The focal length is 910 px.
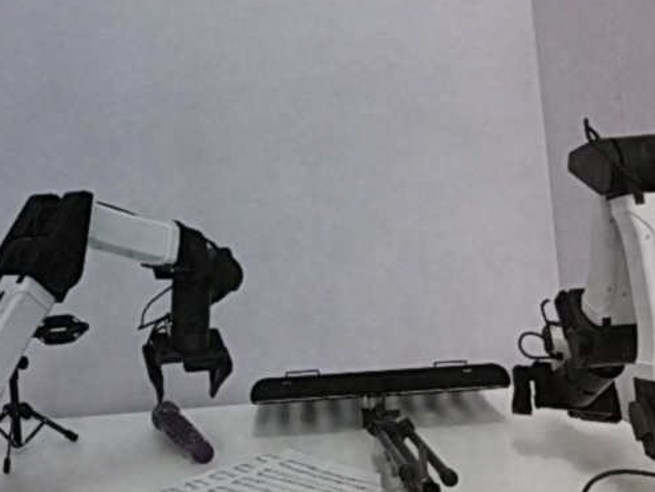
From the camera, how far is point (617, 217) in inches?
41.46

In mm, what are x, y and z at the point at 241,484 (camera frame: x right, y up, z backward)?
(-120, -323, -1274)

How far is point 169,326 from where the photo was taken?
4.472 feet

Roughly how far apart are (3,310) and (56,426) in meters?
0.57

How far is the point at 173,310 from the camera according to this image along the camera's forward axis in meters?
1.29

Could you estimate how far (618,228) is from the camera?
3.635 feet

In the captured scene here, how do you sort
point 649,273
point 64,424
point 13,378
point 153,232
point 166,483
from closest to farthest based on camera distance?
point 649,273
point 153,232
point 166,483
point 13,378
point 64,424

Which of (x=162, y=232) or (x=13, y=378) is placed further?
(x=13, y=378)

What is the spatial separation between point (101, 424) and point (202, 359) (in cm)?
41.3

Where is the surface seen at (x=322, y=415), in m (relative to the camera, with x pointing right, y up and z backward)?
(-0.014, -0.290, -1.625)

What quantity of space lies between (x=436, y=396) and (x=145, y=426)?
52.2 centimetres

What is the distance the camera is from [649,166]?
1016 millimetres

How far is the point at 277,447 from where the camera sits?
145.0 cm

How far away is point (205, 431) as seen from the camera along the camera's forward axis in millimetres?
1560

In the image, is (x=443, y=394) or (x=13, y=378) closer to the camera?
(x=13, y=378)

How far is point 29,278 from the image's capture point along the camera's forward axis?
1.01 metres

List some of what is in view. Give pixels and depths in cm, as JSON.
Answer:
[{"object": "black folding music stand", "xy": [470, 374], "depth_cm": 148.2}, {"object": "black tripod microphone stand", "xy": [23, 410], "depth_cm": 145.0}, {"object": "purple glittery microphone", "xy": [168, 420], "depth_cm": 149.9}]

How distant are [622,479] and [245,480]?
0.48 metres
